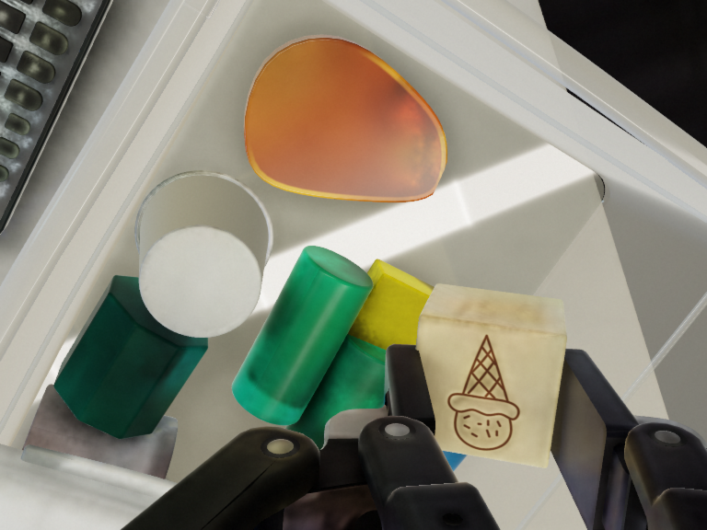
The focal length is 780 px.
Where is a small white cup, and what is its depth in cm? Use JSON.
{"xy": [214, 293], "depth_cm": 24.5}
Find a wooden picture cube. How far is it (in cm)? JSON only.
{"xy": [501, 395], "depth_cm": 16.0}
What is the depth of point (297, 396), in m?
0.287
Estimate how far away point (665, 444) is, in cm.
12.3
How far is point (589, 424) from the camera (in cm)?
14.2
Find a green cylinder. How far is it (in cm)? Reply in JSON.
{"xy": [312, 284], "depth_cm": 27.4}
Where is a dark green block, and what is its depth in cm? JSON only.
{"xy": [127, 374], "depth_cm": 26.2}
